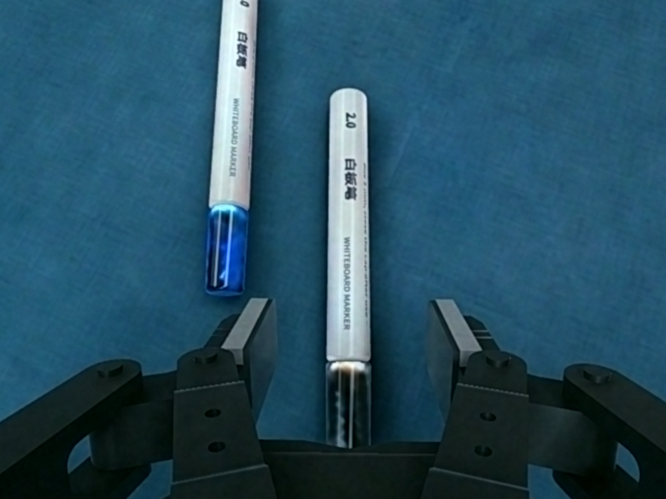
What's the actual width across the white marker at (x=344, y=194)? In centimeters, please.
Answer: 1.5
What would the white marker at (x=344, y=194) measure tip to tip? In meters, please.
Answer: 0.106
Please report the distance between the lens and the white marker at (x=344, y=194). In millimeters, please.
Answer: 194
